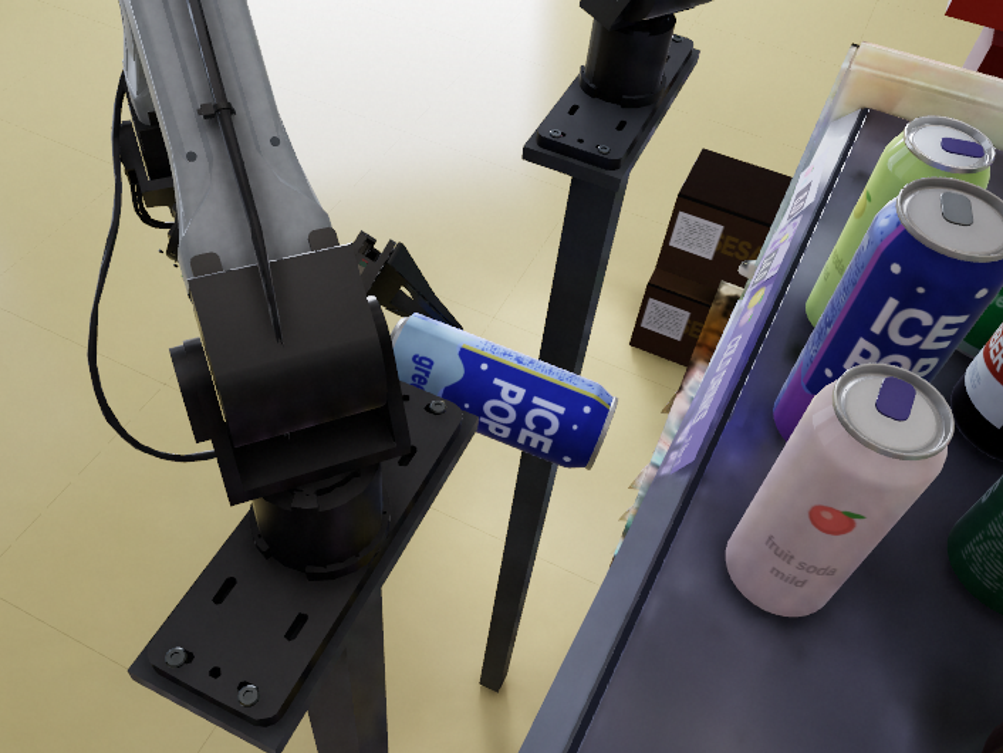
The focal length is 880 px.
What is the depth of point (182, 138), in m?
0.348
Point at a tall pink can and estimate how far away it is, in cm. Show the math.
Pixel: (819, 488)
Endpoints: (785, 444), (886, 532)
Size in the image = sqrt((886 - 785)^2 + (532 - 444)^2) = 134 px
Actual size ≈ 5.7 cm
Distance from the camera = focal length * actual size / size in the image = 880 * 5.7 / 134 = 37.4 cm
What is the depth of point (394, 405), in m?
0.382
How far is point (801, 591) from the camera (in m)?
0.427
